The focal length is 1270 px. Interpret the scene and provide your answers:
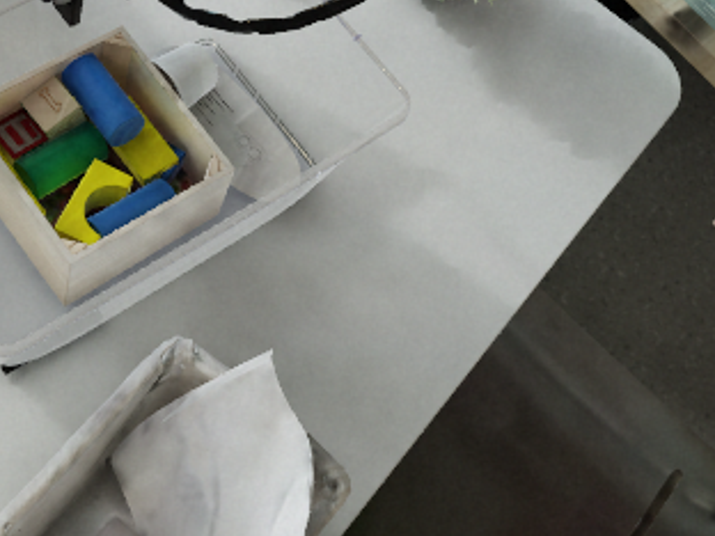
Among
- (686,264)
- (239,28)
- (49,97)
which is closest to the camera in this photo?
(239,28)

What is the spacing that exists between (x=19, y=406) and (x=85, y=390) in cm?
4.4

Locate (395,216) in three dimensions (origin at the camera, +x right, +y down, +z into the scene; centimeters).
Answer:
(2.7, -3.8, 94.1)

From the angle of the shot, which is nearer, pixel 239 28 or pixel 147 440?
pixel 239 28

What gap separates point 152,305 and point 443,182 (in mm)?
247

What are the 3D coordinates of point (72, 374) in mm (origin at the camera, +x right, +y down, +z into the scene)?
(-187, 70, 820)

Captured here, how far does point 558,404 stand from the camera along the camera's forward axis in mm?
1260

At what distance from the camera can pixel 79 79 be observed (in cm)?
84.7

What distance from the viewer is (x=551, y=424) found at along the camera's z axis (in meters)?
1.250

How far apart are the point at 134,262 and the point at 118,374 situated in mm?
80

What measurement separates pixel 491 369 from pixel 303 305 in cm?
40.1

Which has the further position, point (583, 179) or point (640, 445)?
point (640, 445)

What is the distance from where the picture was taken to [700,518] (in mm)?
1254

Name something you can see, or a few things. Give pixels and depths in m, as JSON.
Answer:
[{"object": "yellow block", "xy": [152, 150], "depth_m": 0.866}, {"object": "green cylinder", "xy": [72, 159], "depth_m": 0.842}, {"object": "lined basket", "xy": [56, 534], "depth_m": 0.762}, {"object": "blue block", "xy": [76, 76], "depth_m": 0.847}, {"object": "cube", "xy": [53, 117], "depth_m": 0.840}, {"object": "small beige box", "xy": [81, 273], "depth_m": 0.805}]

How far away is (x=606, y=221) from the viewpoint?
1.911 m

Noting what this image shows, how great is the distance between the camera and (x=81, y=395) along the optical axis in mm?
816

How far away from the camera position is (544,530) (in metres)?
1.209

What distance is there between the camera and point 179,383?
2.560ft
